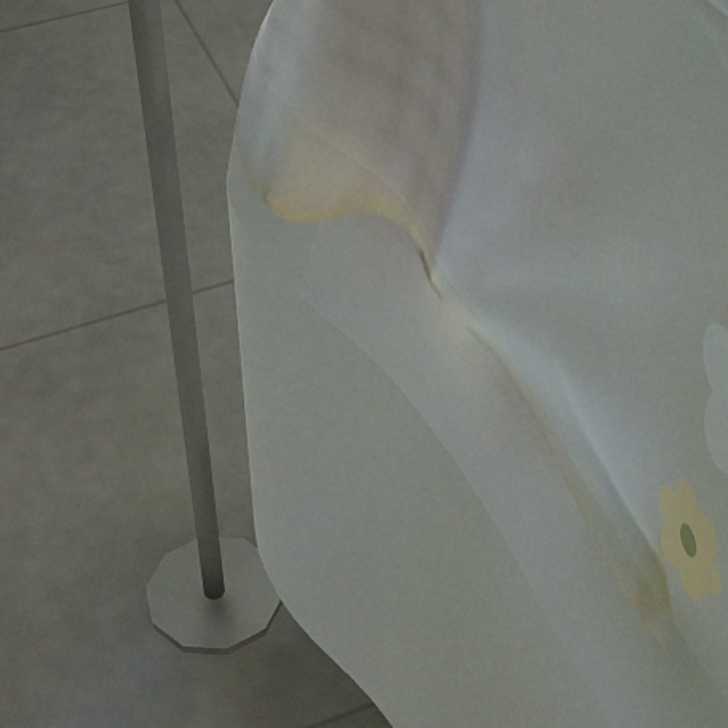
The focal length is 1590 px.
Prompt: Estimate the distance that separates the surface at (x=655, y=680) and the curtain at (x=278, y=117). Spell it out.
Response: Four hundred thirty-seven millimetres

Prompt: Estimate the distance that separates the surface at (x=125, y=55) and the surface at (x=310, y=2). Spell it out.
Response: One thousand three hundred sixty-five millimetres

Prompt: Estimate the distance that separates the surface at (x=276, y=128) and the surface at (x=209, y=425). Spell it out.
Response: Eight hundred eight millimetres

